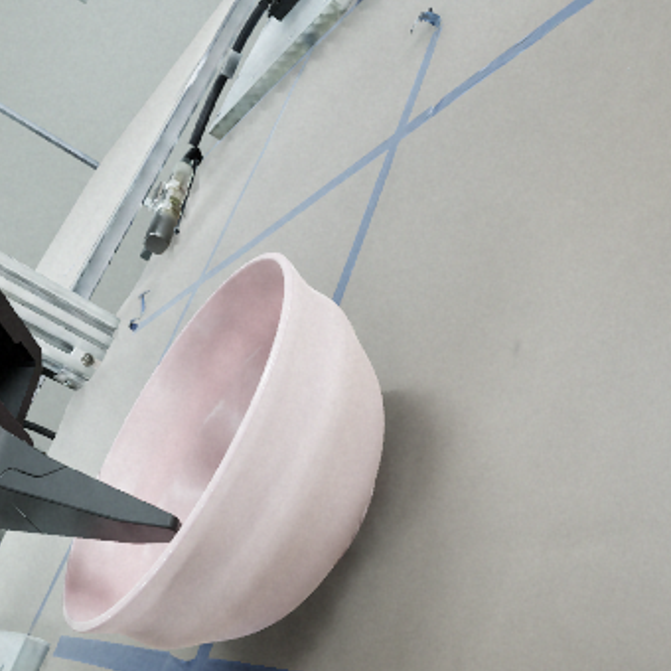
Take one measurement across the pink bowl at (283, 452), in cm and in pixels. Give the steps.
Actual size ≈ 10.3 cm
Edge pixels: (149, 647), (335, 302)
Size in the image = √((335 - 149)² + (647 - 302)²) = 392 px
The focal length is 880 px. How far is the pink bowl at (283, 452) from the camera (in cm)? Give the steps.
Distance = focal length · actual size / size in the image = 880 · 10.3 / 392 = 23.1 cm
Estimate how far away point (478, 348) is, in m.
0.25
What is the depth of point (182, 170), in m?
0.88
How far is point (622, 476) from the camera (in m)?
0.18
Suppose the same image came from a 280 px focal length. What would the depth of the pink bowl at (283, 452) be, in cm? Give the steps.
Distance = focal length · actual size / size in the image = 280 · 10.3 / 392 = 7.4 cm
